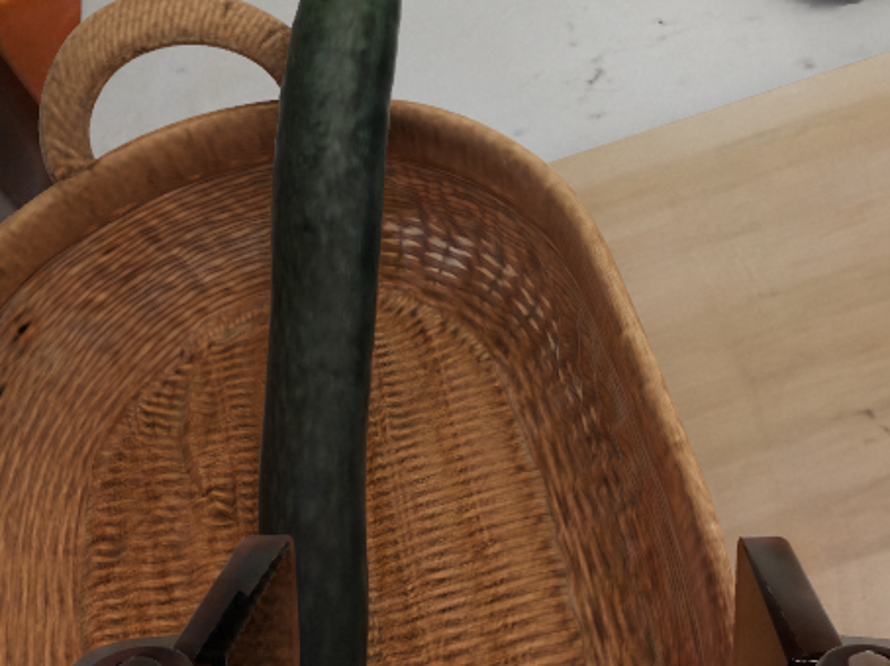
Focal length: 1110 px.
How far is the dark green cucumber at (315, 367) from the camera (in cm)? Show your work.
True size ≈ 3.5 cm
Endpoints: (266, 365), (372, 370)
Apparent size = √((372 − 266)² + (370 − 365)²) = 106 px
Depth = focal length × true size ÷ apparent size = 1110 × 3.5 ÷ 106 = 36.7 cm
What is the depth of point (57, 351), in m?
0.447
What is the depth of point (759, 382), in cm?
42.1
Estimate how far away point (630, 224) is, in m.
0.473
